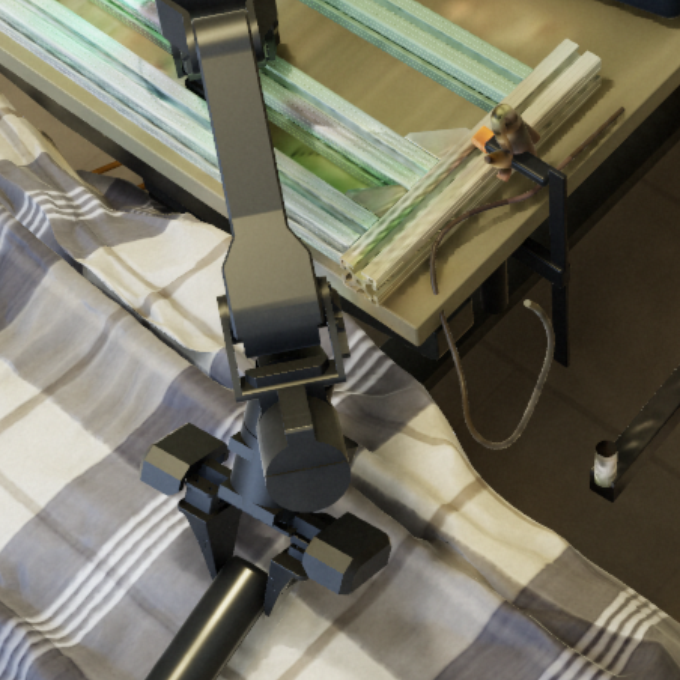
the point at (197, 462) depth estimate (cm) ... 170
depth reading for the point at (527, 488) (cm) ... 262
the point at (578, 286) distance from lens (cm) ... 277
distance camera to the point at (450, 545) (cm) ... 177
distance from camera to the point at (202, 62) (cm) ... 159
